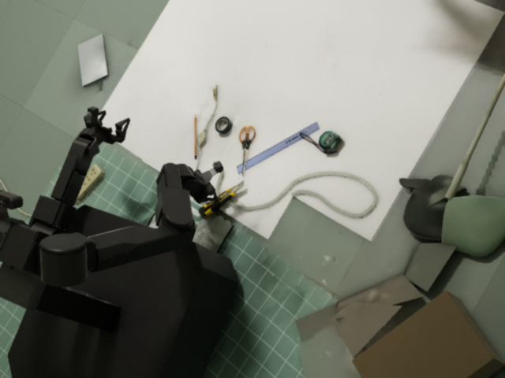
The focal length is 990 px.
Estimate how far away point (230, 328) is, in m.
3.10
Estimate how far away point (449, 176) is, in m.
2.86
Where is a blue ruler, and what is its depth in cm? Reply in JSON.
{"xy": [297, 135], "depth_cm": 319.4}
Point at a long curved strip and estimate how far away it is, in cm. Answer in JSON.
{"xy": [315, 195], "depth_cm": 308.6}
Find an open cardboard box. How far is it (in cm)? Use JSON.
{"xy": [450, 338], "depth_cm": 262.0}
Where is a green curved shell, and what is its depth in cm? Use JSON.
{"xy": [487, 222], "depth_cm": 272.1}
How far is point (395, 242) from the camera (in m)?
2.91
